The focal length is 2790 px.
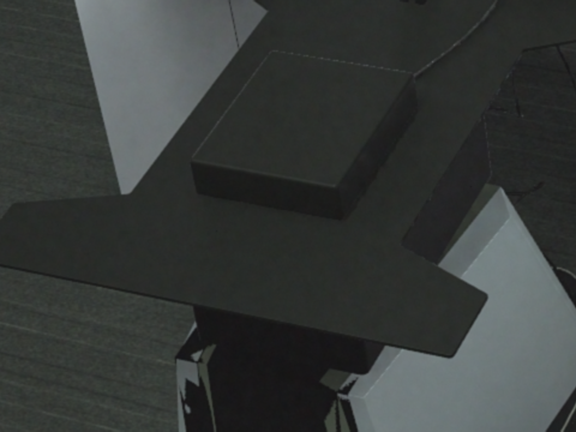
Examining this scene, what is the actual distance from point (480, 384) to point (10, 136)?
1.541 metres

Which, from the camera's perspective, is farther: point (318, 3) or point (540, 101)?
point (540, 101)

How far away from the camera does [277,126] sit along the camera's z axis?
12.285ft

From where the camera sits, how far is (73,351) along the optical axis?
474.1 centimetres

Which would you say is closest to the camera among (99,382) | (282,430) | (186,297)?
(186,297)

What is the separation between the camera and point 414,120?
3.811 meters

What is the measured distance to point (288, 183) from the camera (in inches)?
144.01

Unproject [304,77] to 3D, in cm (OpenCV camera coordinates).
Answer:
(2.2, -19.0, 382.3)

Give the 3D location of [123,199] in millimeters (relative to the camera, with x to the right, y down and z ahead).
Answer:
(-223, -22, 3768)

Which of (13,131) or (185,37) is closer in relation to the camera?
(185,37)

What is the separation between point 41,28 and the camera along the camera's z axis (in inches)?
216.86

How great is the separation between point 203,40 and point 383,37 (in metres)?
0.961

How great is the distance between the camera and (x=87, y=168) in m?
5.132

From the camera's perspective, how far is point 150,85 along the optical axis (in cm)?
477.1

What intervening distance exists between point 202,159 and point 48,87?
1682 millimetres

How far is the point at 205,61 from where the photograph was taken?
16.115ft

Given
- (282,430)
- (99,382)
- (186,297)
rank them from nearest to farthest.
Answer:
(186,297) < (282,430) < (99,382)

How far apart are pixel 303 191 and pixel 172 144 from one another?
27.1cm

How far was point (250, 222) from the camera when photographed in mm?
3690

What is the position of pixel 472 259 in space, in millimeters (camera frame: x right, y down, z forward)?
(259, 62, 3928)

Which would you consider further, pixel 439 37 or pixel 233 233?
pixel 439 37

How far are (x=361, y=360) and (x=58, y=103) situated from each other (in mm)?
1685

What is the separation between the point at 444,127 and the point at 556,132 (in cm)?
124.8
